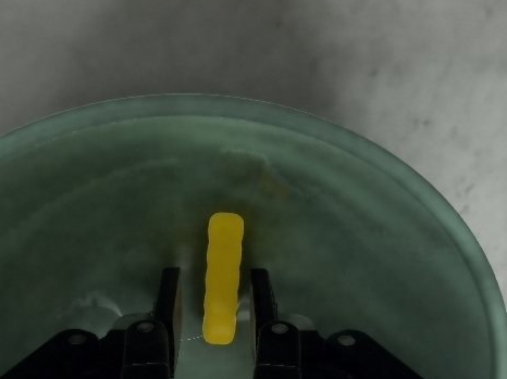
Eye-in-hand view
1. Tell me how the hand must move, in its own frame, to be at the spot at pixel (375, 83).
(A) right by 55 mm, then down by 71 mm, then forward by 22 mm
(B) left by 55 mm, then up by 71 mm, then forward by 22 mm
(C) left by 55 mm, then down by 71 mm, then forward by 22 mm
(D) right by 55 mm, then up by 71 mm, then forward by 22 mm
D
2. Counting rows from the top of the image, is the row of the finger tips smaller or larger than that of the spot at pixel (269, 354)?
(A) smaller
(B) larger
A
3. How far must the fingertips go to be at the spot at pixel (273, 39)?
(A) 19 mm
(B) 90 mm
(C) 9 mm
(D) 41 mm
B
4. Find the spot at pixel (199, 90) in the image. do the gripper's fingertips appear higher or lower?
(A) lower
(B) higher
A
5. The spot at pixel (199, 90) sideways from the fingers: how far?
Left by 5 mm
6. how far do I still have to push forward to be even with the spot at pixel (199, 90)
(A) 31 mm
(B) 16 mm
B
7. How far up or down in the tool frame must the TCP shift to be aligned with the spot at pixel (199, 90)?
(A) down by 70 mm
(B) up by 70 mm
B
